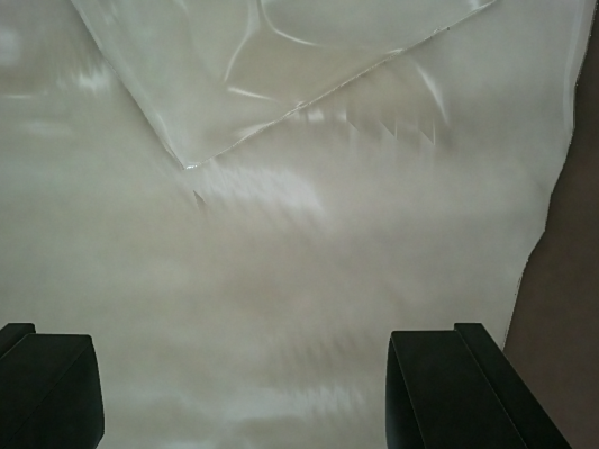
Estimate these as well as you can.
The lateral move that lines the hand up with the point at (x=146, y=292) is 8.2 cm to the left.
The side-to-side move that centers the gripper on the point at (x=447, y=240) is 8.7 cm to the right.
Looking down the gripper's axis, the fingertips are behind the point at (x=447, y=240) by 16.6 cm.
